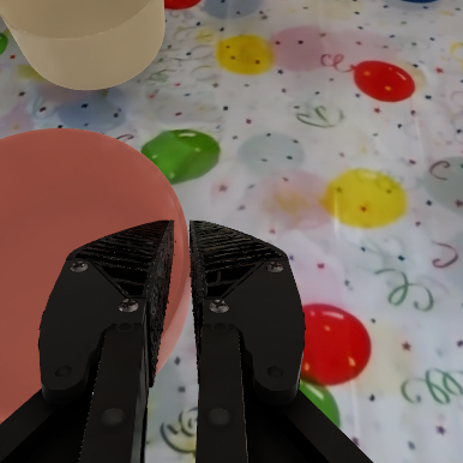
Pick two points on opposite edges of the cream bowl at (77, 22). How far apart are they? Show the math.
Real span ≈ 10.5 cm
Edge pixels: (1, 17), (164, 17)
Span in pixels = 164 - 1 = 163 px
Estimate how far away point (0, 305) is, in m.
0.207
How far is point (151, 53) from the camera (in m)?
0.318
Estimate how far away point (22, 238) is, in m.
0.221
